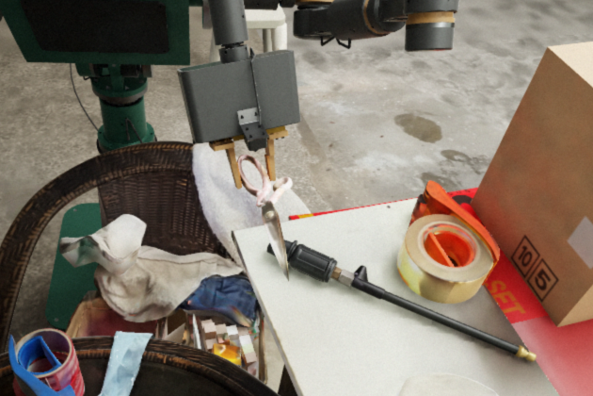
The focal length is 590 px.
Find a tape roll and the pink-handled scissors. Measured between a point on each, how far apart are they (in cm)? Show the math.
Tape roll: pixel (436, 222), depth ≈ 84.6 cm
Pink-handled scissors: pixel (275, 235), depth ≈ 71.5 cm
Gap across the image ≈ 23.4 cm
Depth gap = 84.6 - 71.5 = 13.1 cm
Total distance = √(gap across the image² + depth gap²) = √(23.4² + 13.1²) = 26.8 cm
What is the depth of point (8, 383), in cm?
95.0
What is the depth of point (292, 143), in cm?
261.2
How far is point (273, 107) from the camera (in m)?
0.74
